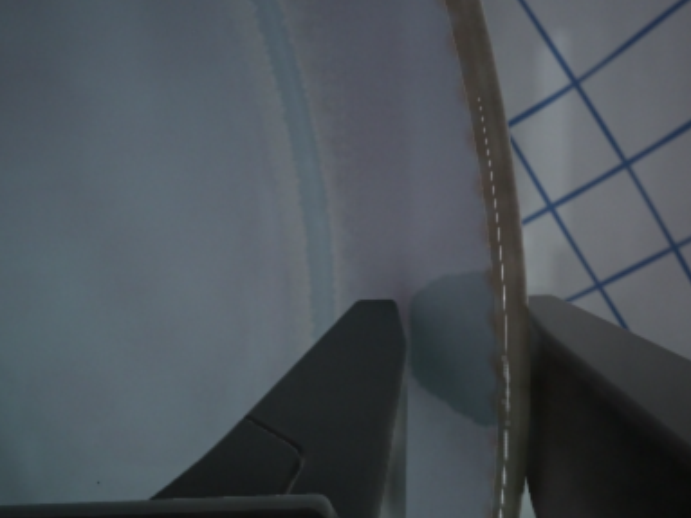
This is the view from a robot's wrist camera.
Comparing how far the spot at pixel (448, 215) and the spot at pixel (96, 60) are from the camera, the farther is the spot at pixel (96, 60).
Of the two, the spot at pixel (325, 399) and the spot at pixel (240, 26), the farther is the spot at pixel (240, 26).
Between the spot at pixel (549, 148) and the spot at pixel (138, 515), the one more in the foreground is the spot at pixel (138, 515).
The camera sees the spot at pixel (468, 517) at a depth of 10.5 centimetres.
